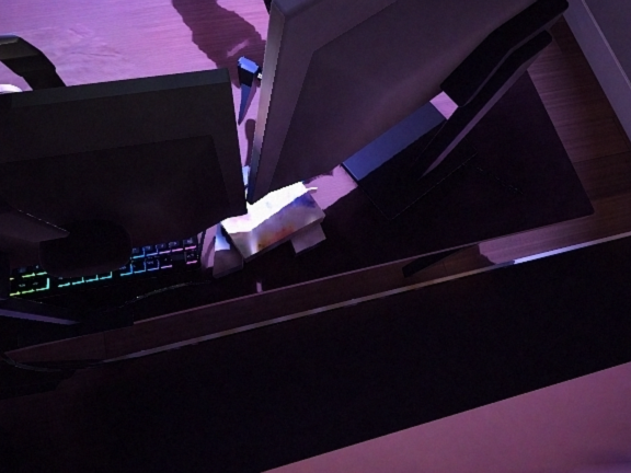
Measured from the camera, the spot at <136, 46> is 702 millimeters away.
Measured from the camera, the spot at <132, 123> is 240 millimeters away.
Measured from the camera, the spot at <594, 235> is 1567 millimeters away.
Measured from the camera, the spot at <564, 42> is 1842 millimeters away.
Measured from the camera, the spot at <335, 230> is 649 millimeters away.
